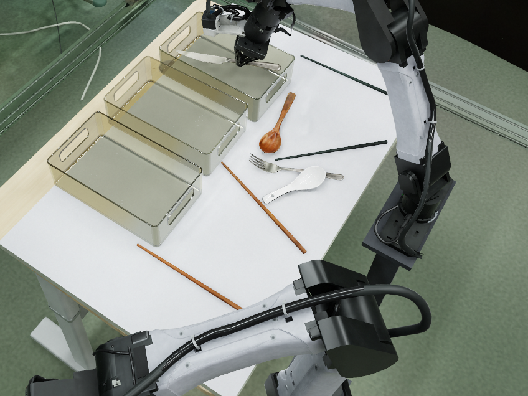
Compared to 1 foot, is the see-through plastic bin @ (107, 167) wider? -> no
Please estimate the real-world length of the see-through plastic bin @ (107, 167), taking its longest visible dimension. Report lengths in feet. Tell me briefly. -> Taking its longest dimension, the see-through plastic bin @ (107, 167) measures about 0.9 feet.
Report the depth value at the see-through plastic bin @ (107, 167). Report lengths in feet. Tell me briefly. -> Along the camera's viewing axis, the see-through plastic bin @ (107, 167) is 4.2 feet out.
